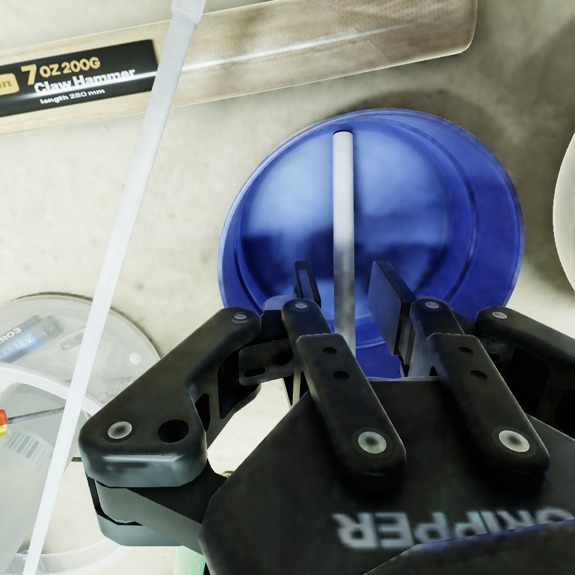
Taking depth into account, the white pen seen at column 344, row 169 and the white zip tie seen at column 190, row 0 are 8.0 cm apart.
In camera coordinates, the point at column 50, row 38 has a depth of 14.8 cm.
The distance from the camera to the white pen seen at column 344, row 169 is 15.9 cm.
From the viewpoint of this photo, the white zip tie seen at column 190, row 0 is 9.8 cm away.
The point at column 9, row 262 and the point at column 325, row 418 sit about 17.6 cm from each other.
